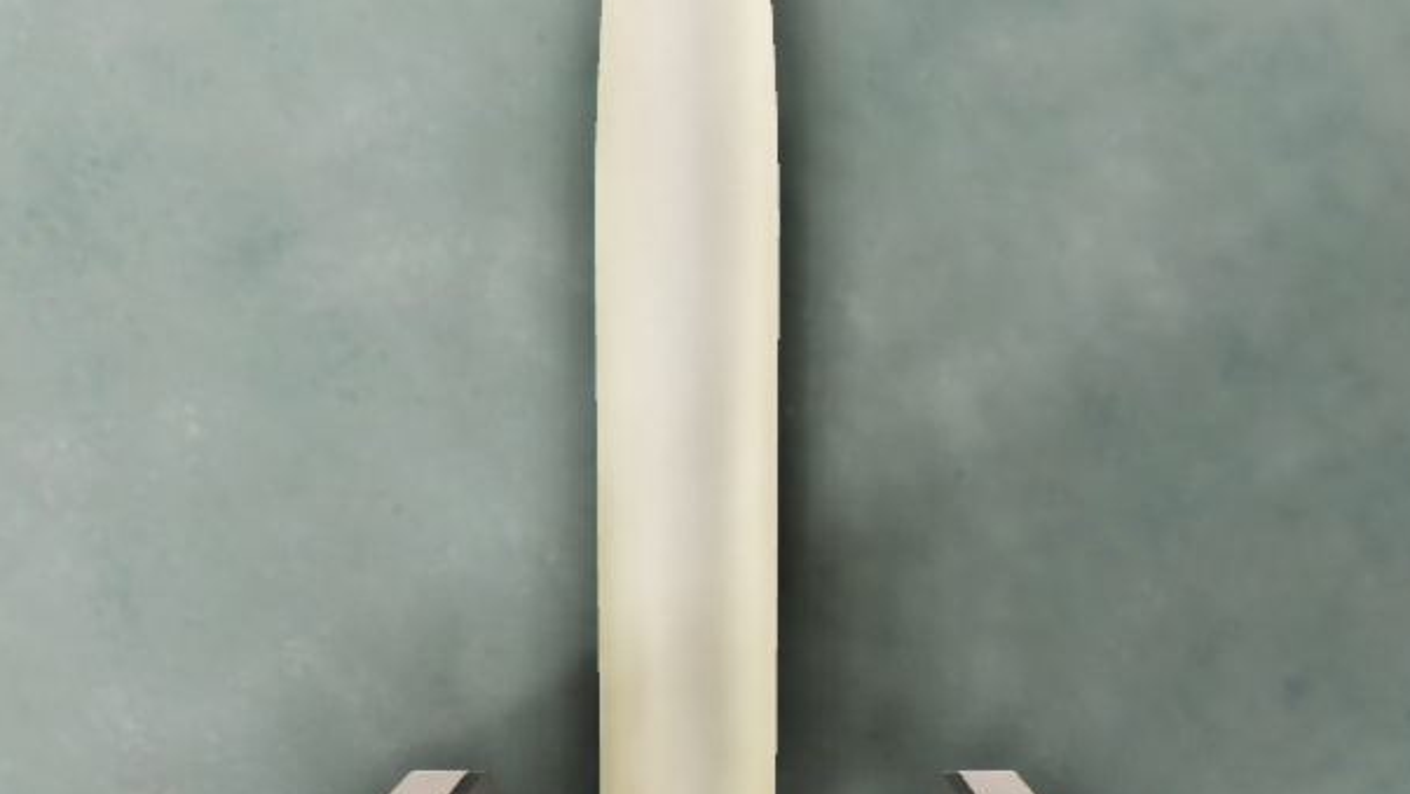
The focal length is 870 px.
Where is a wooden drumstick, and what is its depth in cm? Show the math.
Position in the image: (671, 757)
Opposite edges: (597, 484), (777, 484)
Apparent size = 777 - 597 = 180 px
Actual size ≈ 1.6 cm
Depth = focal length · actual size / apparent size = 870 · 1.6 / 180 = 7.7 cm
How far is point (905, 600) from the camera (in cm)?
8.8
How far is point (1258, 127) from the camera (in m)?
0.085
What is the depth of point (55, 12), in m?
0.084
